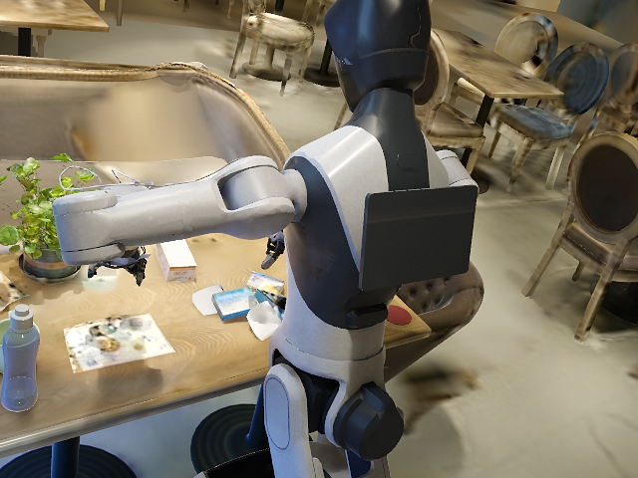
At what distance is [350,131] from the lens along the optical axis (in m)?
1.269

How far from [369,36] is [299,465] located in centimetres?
87.1

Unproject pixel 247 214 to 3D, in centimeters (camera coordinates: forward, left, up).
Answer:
(118.6, 12.0, 4.1)

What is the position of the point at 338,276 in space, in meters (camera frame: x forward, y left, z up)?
(1.319, -0.036, -0.070)

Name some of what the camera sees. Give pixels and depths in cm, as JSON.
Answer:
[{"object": "translucent water bottle", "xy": [17, 342], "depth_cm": 134.7}, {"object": "white box", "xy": [169, 252], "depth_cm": 194.7}, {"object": "dark plant saucer", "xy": [34, 278], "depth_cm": 178.2}, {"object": "white printed paper sheet", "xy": [110, 342], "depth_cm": 166.3}]

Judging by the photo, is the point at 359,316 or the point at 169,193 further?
the point at 359,316

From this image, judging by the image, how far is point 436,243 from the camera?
1.297 metres

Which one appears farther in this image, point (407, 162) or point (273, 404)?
point (273, 404)

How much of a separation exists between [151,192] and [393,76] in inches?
18.30

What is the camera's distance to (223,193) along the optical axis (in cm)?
123.6

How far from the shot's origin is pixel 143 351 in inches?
65.48

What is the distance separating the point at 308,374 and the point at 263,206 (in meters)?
0.438

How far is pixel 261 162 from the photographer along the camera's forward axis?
1227 mm

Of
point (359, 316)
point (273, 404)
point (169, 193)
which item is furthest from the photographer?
point (273, 404)

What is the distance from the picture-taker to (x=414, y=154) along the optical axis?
128.8 cm

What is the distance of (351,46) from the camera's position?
126.7 cm

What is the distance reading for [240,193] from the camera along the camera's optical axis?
120.5 cm

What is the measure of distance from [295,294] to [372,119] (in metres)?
0.385
